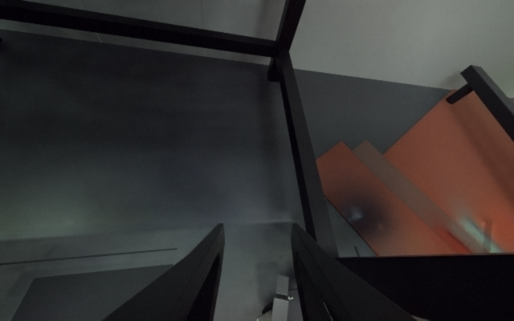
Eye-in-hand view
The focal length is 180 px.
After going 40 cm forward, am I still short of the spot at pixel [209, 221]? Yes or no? no
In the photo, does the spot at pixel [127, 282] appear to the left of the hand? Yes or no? yes
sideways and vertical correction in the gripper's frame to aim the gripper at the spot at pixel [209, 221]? left 12.3 cm, down 25.1 cm
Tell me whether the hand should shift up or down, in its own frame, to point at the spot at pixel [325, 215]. down
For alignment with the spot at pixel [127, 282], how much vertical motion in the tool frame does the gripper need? down 30.7 cm
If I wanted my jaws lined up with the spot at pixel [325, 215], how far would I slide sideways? right 14.3 cm
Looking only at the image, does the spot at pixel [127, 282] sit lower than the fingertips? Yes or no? yes
